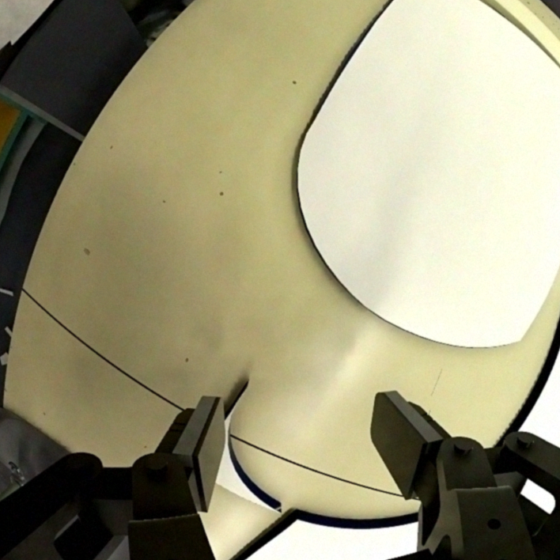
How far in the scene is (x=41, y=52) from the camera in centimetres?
13.4

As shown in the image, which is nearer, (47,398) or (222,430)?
(222,430)

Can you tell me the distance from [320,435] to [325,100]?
0.564ft

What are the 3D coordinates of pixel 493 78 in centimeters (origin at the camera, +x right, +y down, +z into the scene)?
(14.3, -13.1, 12.1)

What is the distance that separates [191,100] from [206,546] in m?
0.169

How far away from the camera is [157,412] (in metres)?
0.137

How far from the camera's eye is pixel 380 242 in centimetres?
12.7

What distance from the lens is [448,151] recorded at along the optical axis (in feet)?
0.409

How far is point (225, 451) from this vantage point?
0.423 ft

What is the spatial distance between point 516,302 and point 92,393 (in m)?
0.254

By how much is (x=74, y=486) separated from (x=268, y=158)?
5.55 inches

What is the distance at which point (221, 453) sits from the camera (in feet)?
0.287

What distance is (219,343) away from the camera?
13.5 centimetres

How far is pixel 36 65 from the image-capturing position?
139 mm

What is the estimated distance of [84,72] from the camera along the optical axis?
0.198 m

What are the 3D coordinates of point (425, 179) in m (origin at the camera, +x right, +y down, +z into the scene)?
(0.073, -0.049, 0.125)

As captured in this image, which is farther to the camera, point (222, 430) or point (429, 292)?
point (429, 292)

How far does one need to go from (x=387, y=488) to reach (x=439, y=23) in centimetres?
30.8

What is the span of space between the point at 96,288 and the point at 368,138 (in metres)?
0.157

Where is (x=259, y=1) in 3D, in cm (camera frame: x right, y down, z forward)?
(-1.1, -17.4, 12.2)
